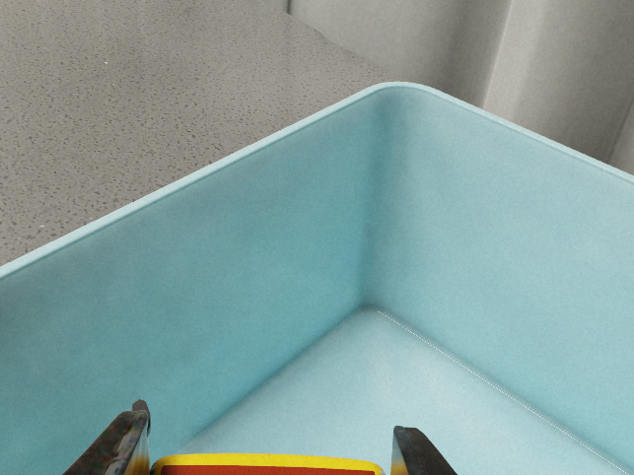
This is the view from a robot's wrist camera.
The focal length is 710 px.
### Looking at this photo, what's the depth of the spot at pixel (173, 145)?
roughly 38.5 cm

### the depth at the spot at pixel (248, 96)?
roughly 43.6 cm

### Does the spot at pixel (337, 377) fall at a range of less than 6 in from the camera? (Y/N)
N

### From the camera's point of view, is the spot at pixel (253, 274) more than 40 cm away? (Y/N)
N

